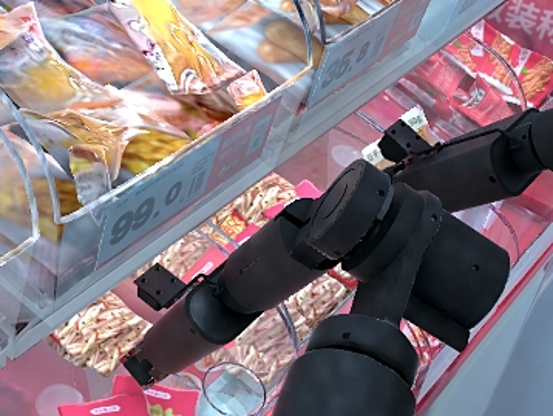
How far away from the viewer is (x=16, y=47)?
0.580 meters

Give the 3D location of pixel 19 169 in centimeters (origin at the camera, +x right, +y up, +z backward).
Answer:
(-12.3, 1.9, -44.6)

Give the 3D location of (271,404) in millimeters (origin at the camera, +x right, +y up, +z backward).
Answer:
(-4, -153, -746)

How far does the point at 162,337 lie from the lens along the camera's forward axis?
26.27 inches

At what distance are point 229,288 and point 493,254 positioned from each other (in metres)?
0.173

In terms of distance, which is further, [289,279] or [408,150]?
[408,150]

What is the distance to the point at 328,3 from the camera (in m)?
0.699

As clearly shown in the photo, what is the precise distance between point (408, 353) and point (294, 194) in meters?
0.528

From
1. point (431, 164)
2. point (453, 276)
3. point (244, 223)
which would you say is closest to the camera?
point (453, 276)

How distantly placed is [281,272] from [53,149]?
161 millimetres

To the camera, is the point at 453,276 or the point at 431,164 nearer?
the point at 453,276

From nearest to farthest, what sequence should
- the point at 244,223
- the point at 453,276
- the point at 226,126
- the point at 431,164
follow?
the point at 453,276 < the point at 226,126 < the point at 431,164 < the point at 244,223

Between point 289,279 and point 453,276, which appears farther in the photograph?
point 289,279

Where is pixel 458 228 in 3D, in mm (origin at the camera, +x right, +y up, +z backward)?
(99, -11, -538)

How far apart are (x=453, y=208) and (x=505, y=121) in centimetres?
8.0

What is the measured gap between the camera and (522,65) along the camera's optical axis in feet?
4.337

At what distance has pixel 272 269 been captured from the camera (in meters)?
0.580

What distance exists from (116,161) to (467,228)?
200mm

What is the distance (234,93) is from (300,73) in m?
0.045

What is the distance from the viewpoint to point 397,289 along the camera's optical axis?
0.504 m

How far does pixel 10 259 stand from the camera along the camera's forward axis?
0.446 meters

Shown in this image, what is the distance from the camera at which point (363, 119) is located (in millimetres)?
952

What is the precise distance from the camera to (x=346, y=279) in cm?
95.5
